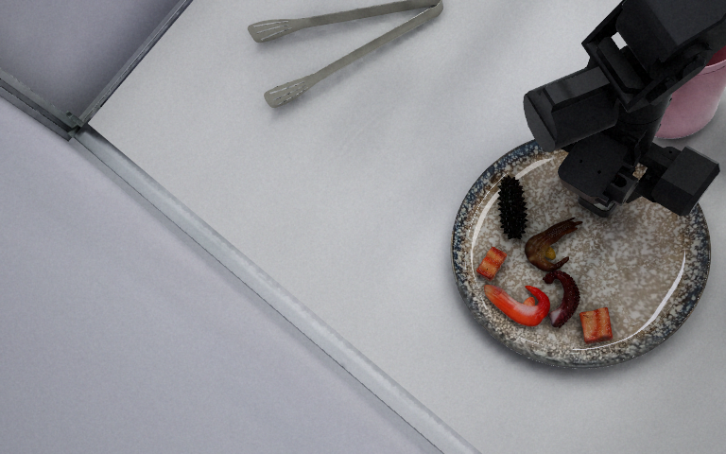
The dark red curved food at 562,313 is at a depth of 0.768 metres.
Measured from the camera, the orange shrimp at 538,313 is 0.777 metres away.
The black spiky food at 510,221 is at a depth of 0.810 metres.
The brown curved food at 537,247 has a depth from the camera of 0.799 metres.
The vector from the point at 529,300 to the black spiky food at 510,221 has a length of 0.092 metres.
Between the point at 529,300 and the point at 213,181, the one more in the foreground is the point at 529,300.
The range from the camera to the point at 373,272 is 0.866 metres.
